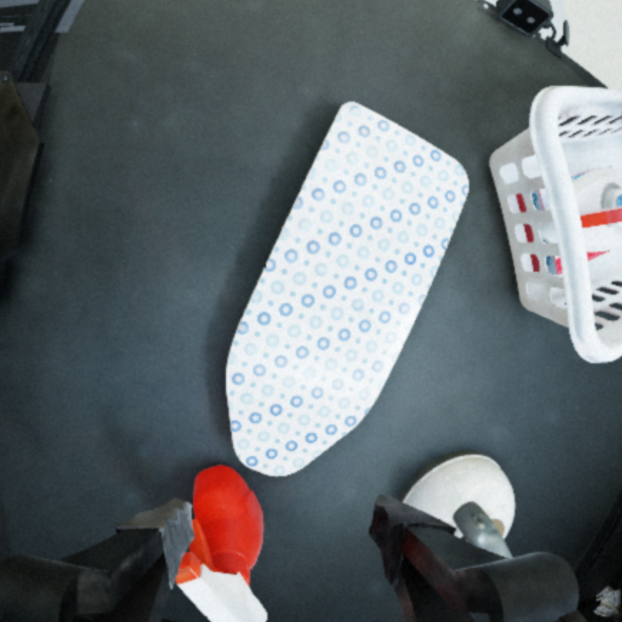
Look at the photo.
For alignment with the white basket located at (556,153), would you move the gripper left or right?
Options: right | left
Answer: right
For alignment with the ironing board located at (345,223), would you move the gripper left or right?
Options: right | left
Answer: right
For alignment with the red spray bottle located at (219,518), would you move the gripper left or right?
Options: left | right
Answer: left
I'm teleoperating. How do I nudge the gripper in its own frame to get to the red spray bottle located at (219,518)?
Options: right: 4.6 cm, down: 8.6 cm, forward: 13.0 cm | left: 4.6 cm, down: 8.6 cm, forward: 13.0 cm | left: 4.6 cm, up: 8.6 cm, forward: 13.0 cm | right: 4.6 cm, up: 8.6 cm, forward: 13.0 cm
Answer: left: 4.6 cm, down: 8.6 cm, forward: 13.0 cm
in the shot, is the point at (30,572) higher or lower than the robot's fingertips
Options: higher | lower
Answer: lower
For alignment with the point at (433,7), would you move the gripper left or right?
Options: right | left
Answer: right
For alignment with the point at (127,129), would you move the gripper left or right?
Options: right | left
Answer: left
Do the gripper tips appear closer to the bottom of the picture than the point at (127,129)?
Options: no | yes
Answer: yes
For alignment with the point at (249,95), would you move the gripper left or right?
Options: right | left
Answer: left
